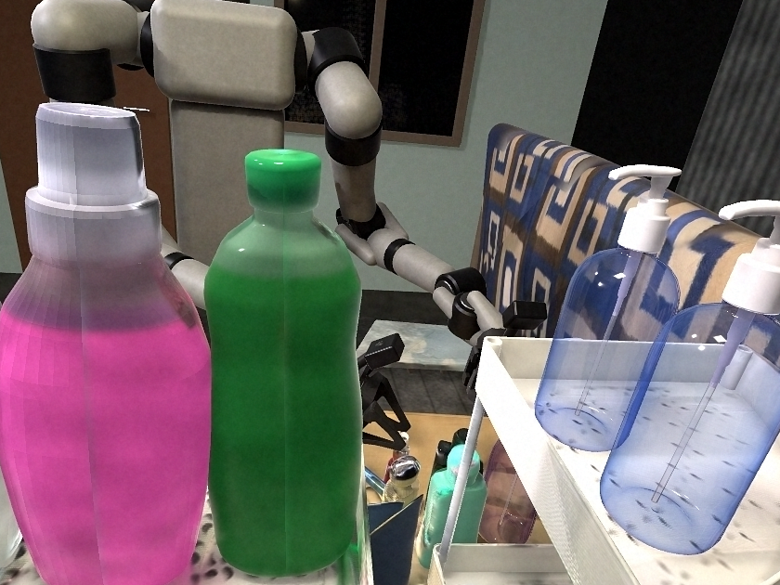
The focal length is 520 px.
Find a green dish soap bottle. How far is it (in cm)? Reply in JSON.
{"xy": [306, 447], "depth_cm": 26.4}
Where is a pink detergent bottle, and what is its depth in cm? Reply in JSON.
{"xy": [104, 435], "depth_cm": 23.1}
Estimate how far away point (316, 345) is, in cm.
24.6
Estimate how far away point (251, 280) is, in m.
0.232
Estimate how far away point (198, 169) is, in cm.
82.0
